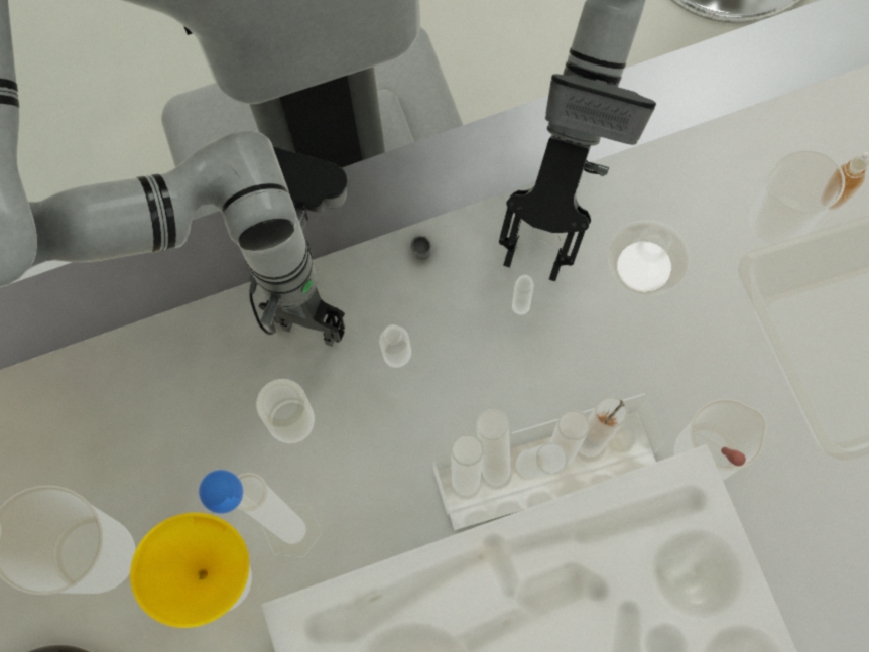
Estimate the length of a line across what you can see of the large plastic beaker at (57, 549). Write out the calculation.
Actual size ≈ 10.2 cm
Opposite edges: (27, 593), (90, 503)
Size in pixels = √((90 − 27)² + (593 − 503)²) = 110 px
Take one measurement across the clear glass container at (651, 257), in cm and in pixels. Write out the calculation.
Actual size ≈ 8.9 cm
Opposite edges: (608, 257), (689, 257)
Size in pixels = 689 − 608 = 81 px
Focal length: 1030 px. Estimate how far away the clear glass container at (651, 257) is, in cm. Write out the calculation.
Distance = focal length × actual size / size in pixels = 1030 × 8.9 / 81 = 113.2 cm
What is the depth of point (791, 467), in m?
1.114
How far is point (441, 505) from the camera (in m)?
1.128
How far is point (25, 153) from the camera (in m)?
2.130
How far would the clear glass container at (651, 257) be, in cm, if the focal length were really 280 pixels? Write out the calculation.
Distance = focal length × actual size / size in pixels = 280 × 8.9 / 81 = 30.8 cm
